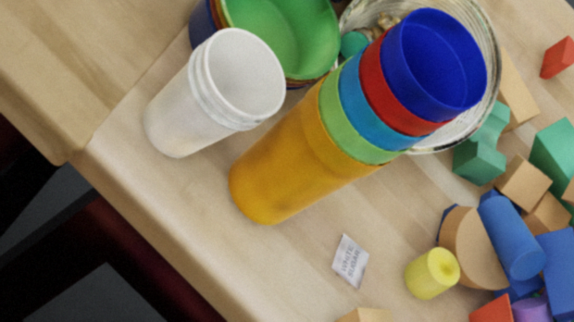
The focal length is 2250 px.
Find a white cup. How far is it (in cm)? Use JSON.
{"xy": [208, 105], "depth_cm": 181.4}
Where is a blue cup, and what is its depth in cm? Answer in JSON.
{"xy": [395, 142], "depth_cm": 178.4}
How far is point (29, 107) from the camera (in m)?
1.829
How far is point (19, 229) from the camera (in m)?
2.990
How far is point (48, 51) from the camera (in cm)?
185.8
